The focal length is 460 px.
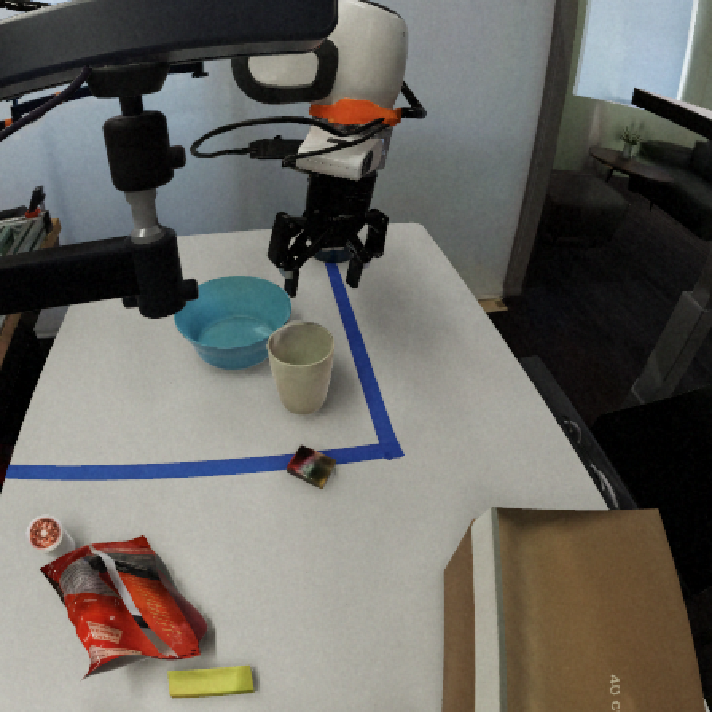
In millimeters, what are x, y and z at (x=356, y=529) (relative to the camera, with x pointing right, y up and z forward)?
(1, -191, 483)

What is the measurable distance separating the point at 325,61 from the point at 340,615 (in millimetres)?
533

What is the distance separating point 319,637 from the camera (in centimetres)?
38.9

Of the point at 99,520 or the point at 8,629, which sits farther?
the point at 99,520

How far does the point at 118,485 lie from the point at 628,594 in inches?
21.24

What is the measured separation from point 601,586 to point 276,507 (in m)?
0.344

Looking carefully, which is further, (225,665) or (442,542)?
(442,542)

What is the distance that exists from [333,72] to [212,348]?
1.232 ft

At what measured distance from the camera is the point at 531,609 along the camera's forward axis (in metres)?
0.286

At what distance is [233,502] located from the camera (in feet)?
1.625

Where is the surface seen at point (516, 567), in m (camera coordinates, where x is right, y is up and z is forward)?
(0.121, -0.162, 0.311)

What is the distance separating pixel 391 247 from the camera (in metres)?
0.957

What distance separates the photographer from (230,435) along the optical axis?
1.857 ft

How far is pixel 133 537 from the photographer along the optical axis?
0.444 metres

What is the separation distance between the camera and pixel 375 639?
391 millimetres

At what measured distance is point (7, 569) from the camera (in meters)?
0.378

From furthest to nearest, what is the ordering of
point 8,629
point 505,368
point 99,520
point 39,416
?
1. point 505,368
2. point 39,416
3. point 99,520
4. point 8,629
